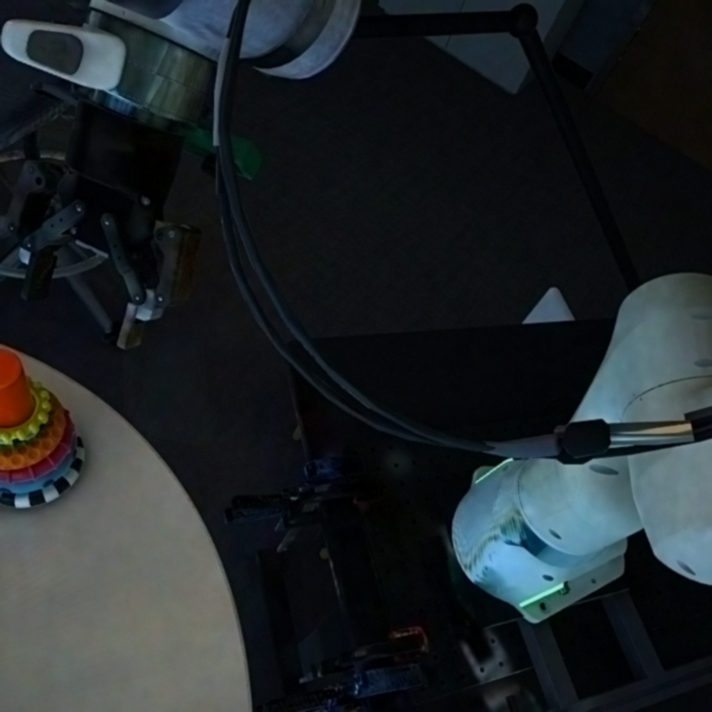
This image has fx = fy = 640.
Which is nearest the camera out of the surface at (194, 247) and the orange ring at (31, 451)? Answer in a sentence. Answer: The surface at (194, 247) is closer to the camera.
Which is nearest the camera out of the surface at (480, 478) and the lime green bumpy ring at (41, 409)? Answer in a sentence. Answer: The lime green bumpy ring at (41, 409) is closer to the camera.
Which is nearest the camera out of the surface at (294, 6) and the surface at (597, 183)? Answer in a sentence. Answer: The surface at (294, 6) is closer to the camera.
